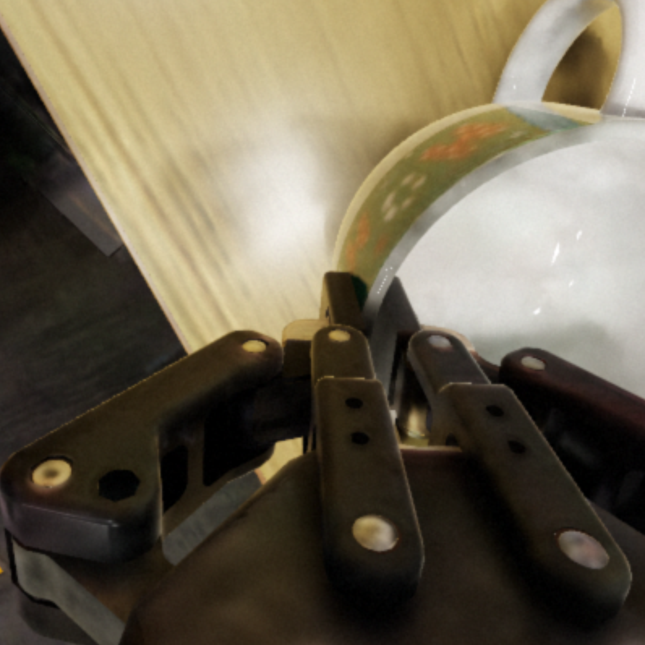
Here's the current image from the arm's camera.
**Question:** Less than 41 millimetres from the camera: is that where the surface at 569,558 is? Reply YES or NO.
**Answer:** NO

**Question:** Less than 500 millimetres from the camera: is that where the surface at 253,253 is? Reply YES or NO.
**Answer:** YES

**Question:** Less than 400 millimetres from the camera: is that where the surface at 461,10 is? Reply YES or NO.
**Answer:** YES

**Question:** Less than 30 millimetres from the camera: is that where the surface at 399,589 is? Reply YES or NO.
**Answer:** NO

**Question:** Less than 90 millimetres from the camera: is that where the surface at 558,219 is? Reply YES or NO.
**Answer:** NO

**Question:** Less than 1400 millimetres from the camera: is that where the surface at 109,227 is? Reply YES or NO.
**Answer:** YES

